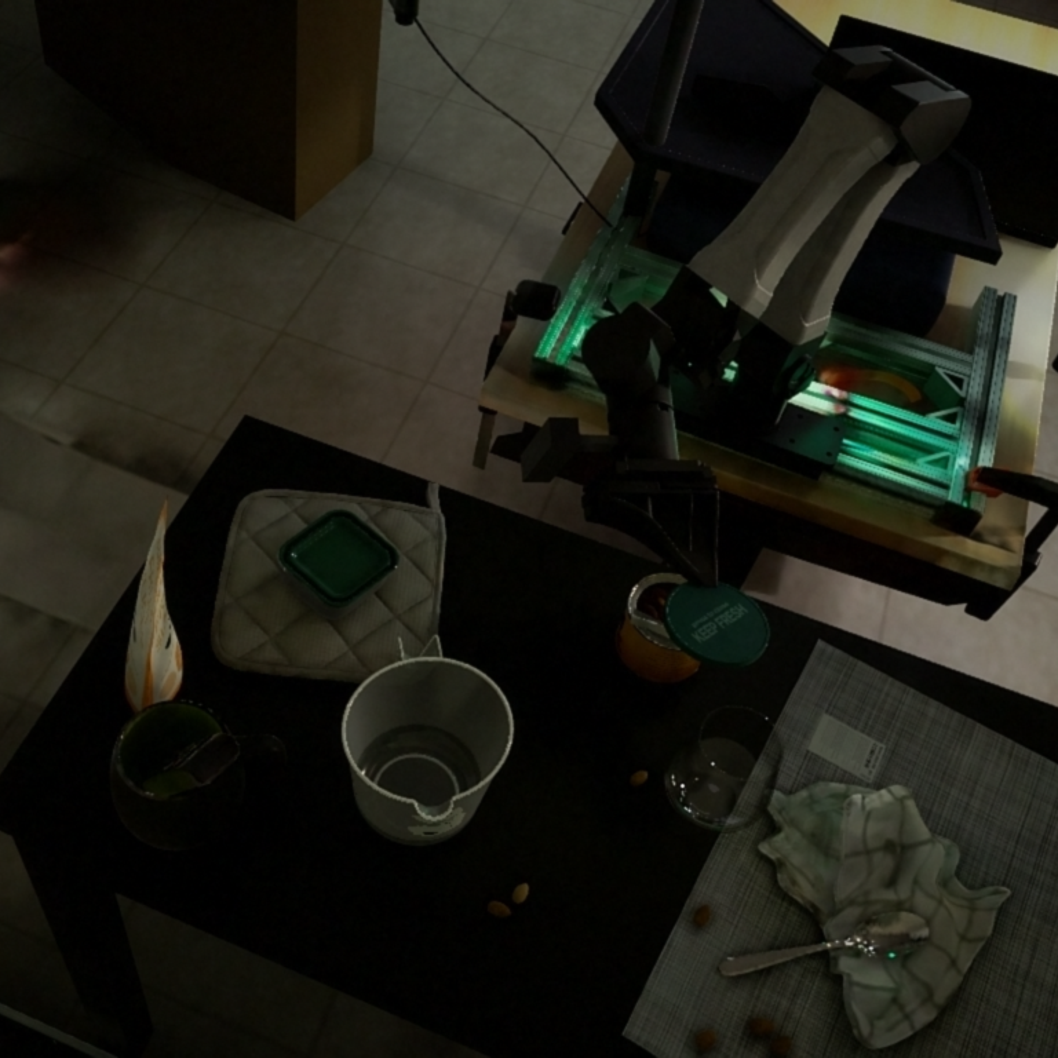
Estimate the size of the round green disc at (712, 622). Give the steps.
Physical span ≈ 8.7 cm
Endpoints: (666, 599), (765, 648)
Span in the image = √((765 - 666)² + (648 - 599)²) = 110 px
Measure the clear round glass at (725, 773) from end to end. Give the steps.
Physical span ≈ 10.9 cm
Endpoints: (682, 816), (774, 725)
Span in the image = √((774 - 682)² + (816 - 725)²) = 129 px
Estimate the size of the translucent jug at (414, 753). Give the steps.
Physical span ≈ 15.3 cm
Endpoints: (363, 816), (480, 672)
Span in the image = √((480 - 363)² + (816 - 672)²) = 186 px
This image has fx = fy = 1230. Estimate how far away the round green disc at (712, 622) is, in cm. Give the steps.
Depth = focal length · physical span / span in the image = 1230 · 8.7 / 110 = 97.3 cm
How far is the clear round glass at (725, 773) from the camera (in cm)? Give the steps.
Depth = focal length · physical span / span in the image = 1230 · 10.9 / 129 = 103.9 cm
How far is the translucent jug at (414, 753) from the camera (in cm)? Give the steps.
Depth = focal length · physical span / span in the image = 1230 · 15.3 / 186 = 101.2 cm
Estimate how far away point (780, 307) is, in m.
1.17
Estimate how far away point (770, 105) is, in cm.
148.5
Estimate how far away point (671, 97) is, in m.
1.41
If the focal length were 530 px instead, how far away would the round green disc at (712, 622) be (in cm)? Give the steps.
Depth = focal length · physical span / span in the image = 530 · 8.7 / 110 = 41.9 cm
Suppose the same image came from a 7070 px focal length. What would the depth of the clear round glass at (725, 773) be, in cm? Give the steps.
Depth = focal length · physical span / span in the image = 7070 · 10.9 / 129 = 597.4 cm
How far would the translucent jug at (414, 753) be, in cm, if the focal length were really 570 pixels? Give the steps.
Depth = focal length · physical span / span in the image = 570 · 15.3 / 186 = 46.9 cm
